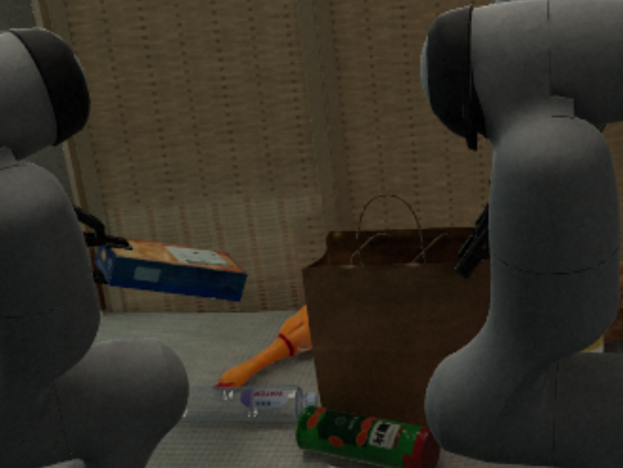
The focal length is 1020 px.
> Give me the range from the camera to the spot at (x=332, y=16).
About 1.86 m.
> From the camera, how far is the clear water bottle at pixel (x=254, y=406)?
About 1.61 m.
> Camera distance of the spot at (x=483, y=410)?
About 0.91 m.
> What's the length of the vector from the spot at (x=570, y=271) to the clear water bottle at pixel (x=254, y=406)?
About 0.89 m.
> Which of the spot at (x=570, y=271) or the spot at (x=239, y=110) is the shorter distance from the camera?
The spot at (x=570, y=271).
> how far away is the spot at (x=402, y=444) from the camera in this shot
About 1.43 m.
> Can you tell how far the spot at (x=453, y=232) is from the camera?
About 1.57 m.
> distance from camera to the spot at (x=38, y=357)?
About 0.93 m.
